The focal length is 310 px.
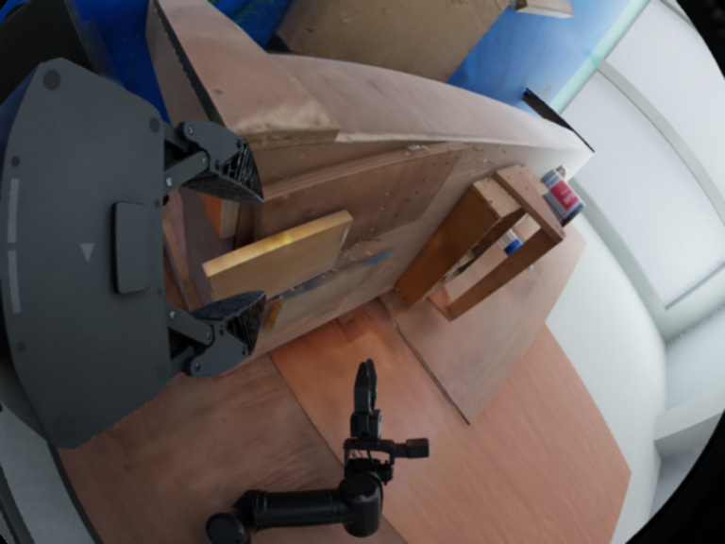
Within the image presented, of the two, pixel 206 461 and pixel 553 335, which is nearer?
pixel 206 461

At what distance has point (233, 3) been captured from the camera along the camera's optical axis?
1.750 ft

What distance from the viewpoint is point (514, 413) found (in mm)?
976

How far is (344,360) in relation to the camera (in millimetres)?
839

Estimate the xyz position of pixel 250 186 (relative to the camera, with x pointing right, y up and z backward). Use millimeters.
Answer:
(-61, 47, -157)

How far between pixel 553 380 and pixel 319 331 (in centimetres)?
109.8

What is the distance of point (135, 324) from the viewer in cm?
6.1

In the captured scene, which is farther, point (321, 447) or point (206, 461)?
point (321, 447)

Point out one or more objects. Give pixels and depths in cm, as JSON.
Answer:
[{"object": "wooden offcut", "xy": [261, 259], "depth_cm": 28.4}, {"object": "wooden tool caddy", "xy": [524, 188], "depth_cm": 60.1}]

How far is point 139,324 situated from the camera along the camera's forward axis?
0.203 feet

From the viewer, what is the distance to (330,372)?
803 mm

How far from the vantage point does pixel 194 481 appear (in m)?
0.51

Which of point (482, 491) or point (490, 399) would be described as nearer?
point (482, 491)

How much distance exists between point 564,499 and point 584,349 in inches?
36.30

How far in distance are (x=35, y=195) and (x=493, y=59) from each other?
192.9cm

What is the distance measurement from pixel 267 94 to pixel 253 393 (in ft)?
2.20

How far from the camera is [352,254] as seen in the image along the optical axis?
52.4 centimetres

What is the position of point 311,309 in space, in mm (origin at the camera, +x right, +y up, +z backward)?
(-98, -73, -592)
